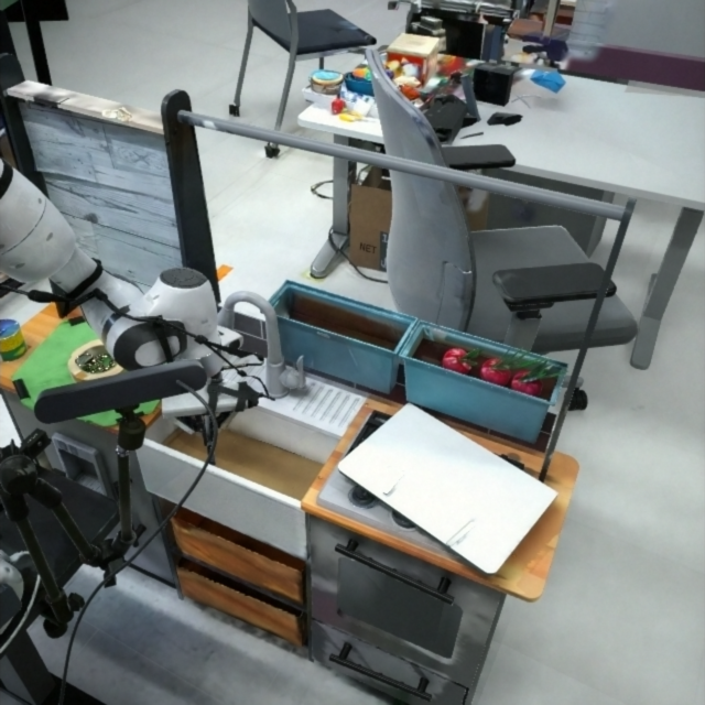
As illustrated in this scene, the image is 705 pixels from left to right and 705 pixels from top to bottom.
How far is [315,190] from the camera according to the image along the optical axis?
10.162 feet

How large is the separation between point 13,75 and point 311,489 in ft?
2.812

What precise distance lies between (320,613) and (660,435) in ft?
3.969

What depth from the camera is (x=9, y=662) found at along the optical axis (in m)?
1.288

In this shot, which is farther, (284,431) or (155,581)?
(155,581)

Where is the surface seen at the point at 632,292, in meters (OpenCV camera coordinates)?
(1.019, -0.218, 2.598)

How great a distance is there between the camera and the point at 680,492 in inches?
75.47

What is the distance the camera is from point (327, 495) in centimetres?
115.1

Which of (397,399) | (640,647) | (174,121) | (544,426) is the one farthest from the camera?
(640,647)

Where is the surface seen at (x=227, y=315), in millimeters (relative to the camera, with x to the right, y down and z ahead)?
(-218, -64, 1247)

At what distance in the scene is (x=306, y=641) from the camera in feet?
4.972

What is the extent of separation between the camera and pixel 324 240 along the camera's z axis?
2.797 m

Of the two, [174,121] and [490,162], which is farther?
[490,162]

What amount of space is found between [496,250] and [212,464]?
987mm

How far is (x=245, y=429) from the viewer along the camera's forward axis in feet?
4.549

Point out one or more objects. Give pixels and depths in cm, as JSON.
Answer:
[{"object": "radish", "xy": [459, 364], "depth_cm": 117.0}, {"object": "white board", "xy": [458, 484], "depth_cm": 113.8}, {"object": "grey faucet", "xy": [263, 304], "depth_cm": 121.0}]

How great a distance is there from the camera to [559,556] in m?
1.758

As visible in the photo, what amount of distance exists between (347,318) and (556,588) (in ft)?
2.890
